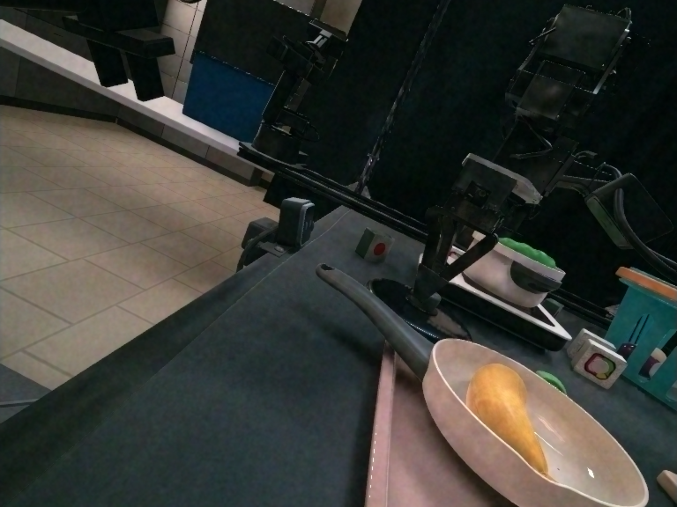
> I need to know if the white pot at (512, 270) is closer than 30 centimetres to the camera.
No
> I need to know if the blue basket at (653, 290) is closer than 30 centimetres to the camera.
No
> I need to know if the spot at pixel (81, 79) is closer than 76 centimetres to the camera.
No
> I need to know if the small block at (369, 247) is closer than 30 centimetres to the camera.
No
